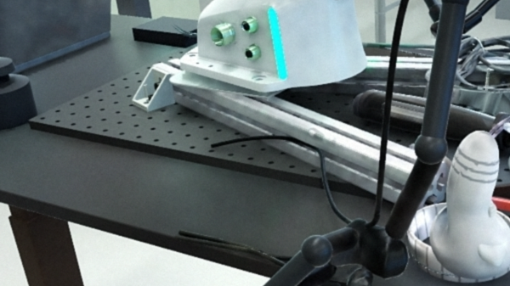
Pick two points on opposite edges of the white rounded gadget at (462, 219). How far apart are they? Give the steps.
True size ≈ 11.3 cm
Endpoints: (460, 144), (464, 282)
Size in the image = √((464 - 460)² + (282 - 144)²) = 138 px
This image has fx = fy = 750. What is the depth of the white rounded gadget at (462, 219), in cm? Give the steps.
Distance from the camera = focal length × true size / size in the image = 750 × 11.3 / 138 = 61.4 cm
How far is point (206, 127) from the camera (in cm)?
87.7
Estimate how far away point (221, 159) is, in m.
0.801
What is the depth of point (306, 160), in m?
0.777
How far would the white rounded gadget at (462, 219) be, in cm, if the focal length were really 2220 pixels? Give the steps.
Distance from the camera = focal length × true size / size in the image = 2220 × 11.3 / 138 = 181.8 cm
